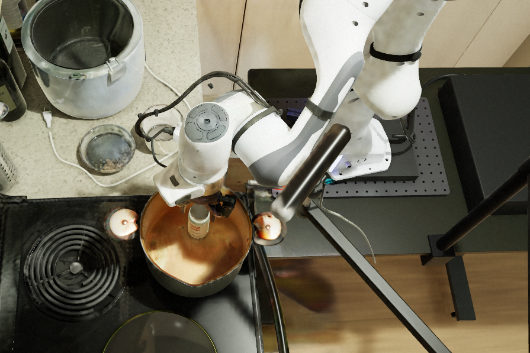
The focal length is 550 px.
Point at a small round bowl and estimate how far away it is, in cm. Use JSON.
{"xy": [93, 152], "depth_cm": 137.3}
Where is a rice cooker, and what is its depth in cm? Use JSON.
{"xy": [86, 87], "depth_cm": 125.7}
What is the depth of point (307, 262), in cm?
226.3
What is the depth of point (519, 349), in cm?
217.8
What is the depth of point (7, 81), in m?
1.277
